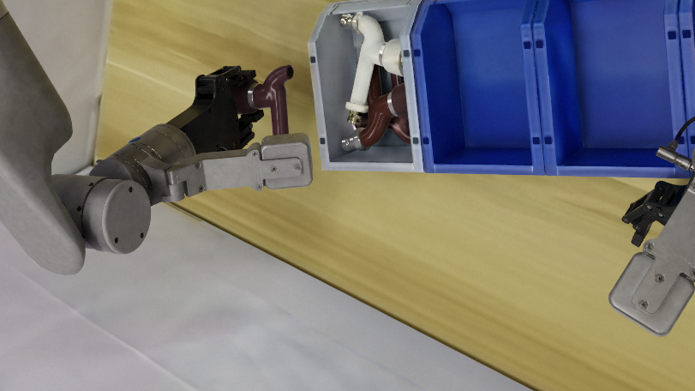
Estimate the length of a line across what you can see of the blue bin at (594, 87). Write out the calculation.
Physical size ≈ 12.2 cm
Edge pixels: (536, 72), (682, 70)
Size in pixels = √((682 − 536)² + (72 − 70)²) = 146 px
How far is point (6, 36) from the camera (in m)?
0.654
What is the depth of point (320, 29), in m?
0.948
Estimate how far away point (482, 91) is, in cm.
91.7
